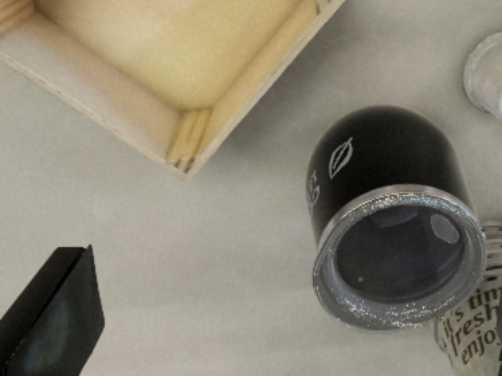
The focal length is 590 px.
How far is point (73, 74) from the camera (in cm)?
30.7
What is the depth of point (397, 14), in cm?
33.6
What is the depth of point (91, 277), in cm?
12.2
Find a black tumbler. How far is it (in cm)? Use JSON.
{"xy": [392, 241], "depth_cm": 28.3}
